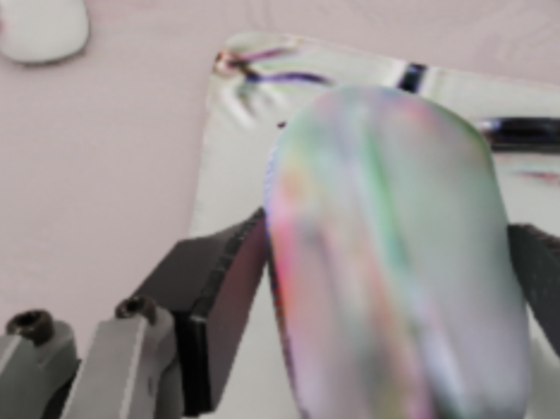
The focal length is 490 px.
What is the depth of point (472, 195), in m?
0.129
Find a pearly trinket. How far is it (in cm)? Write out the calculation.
Location: (451, 336)
Edge pixels: (273, 300), (509, 253)
Apparent size = √((509 - 273)² + (300 - 253)²) = 241 px
Actual size ≈ 6.0 cm
Distance from the camera = focal length · actual size / apparent size = 490 · 6.0 / 241 = 12.2 cm
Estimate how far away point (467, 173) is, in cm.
13.0
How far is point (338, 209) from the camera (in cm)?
12.2
